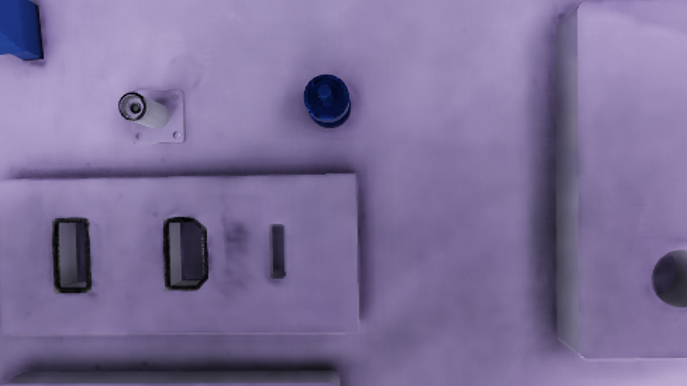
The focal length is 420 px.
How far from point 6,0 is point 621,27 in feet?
0.594

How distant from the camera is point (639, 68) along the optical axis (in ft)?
0.401

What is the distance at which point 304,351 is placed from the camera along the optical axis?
139 mm

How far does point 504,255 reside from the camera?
0.449ft

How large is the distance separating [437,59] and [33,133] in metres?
0.137

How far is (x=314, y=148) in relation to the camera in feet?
0.460

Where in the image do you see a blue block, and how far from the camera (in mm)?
(3, 16), 127 mm

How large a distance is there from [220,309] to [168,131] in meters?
0.060

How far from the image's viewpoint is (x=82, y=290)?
0.134 metres

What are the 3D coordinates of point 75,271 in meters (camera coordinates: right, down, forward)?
(-0.090, 0.027, 0.143)

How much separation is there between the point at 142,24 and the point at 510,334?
0.159m

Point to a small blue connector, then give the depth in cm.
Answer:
(323, 109), 12.7 cm

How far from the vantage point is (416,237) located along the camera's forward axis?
138mm

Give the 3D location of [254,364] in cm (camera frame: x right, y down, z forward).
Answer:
(-3.0, 5.8, 14.0)

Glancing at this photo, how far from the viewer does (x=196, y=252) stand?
144 millimetres

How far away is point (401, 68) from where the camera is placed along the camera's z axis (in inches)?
5.48
